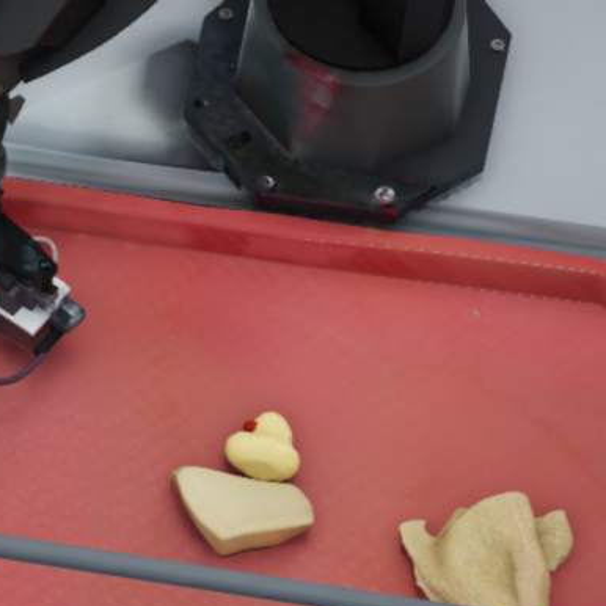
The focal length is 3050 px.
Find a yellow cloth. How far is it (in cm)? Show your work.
Location: (479, 550)
Endpoints: (400, 534), (564, 560)
Apparent size = √((564 - 400)² + (560 - 534)²) = 166 px
Physical size ≈ 7.4 cm
Depth = focal length × physical size / apparent size = 3050 × 7.4 / 166 = 136.0 cm
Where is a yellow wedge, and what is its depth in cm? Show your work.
Location: (258, 503)
Endpoints: (194, 522), (276, 482)
Apparent size = √((276 - 194)² + (522 - 482)²) = 91 px
Physical size ≈ 4.1 cm
Depth = focal length × physical size / apparent size = 3050 × 4.1 / 91 = 137.4 cm
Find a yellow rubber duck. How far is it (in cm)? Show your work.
Location: (266, 448)
Endpoints: (230, 461), (291, 440)
Apparent size = √((291 - 230)² + (461 - 440)²) = 65 px
Physical size ≈ 2.9 cm
Depth = focal length × physical size / apparent size = 3050 × 2.9 / 65 = 136.1 cm
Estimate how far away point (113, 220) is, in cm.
145.3
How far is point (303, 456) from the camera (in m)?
1.401
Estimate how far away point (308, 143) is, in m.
1.443
